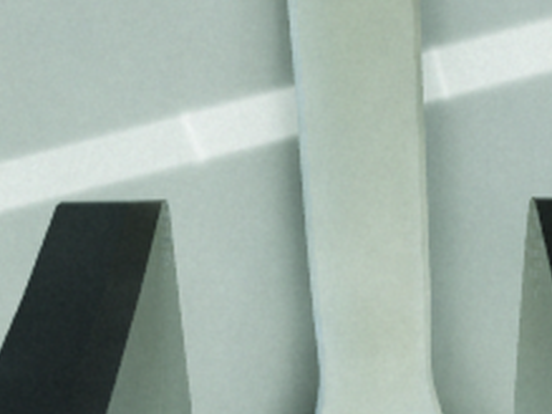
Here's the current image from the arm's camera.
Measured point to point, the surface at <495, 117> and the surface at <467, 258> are 0.8 inches apart.
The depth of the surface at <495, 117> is 5.4 inches.
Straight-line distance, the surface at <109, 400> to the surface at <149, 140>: 3.1 inches.
